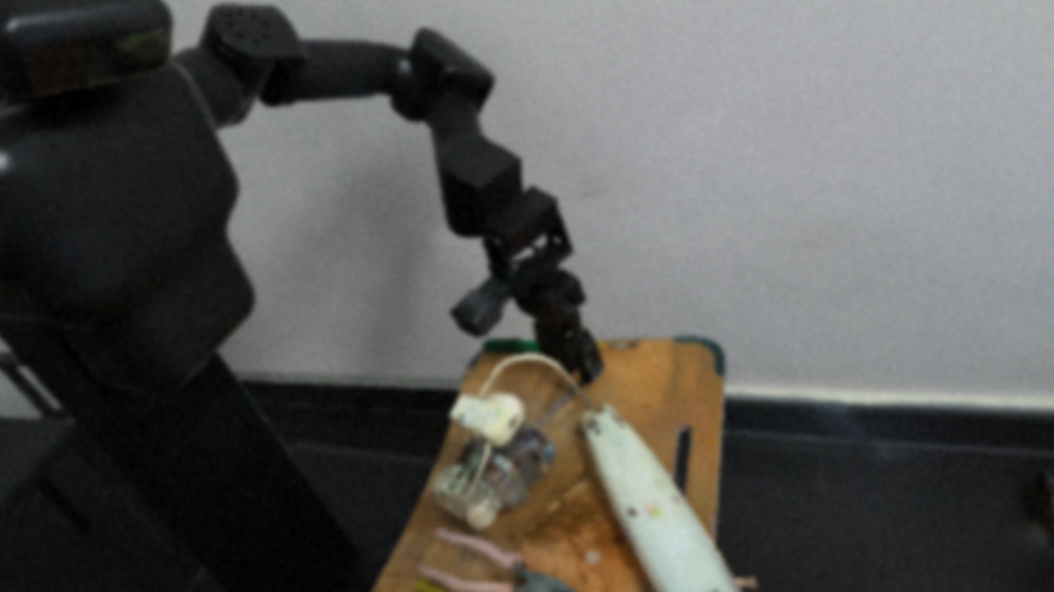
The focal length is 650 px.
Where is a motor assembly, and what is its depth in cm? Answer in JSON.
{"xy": [511, 446], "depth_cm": 77.4}
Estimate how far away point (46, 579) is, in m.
1.748
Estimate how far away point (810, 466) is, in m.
1.226
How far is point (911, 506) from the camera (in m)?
1.101
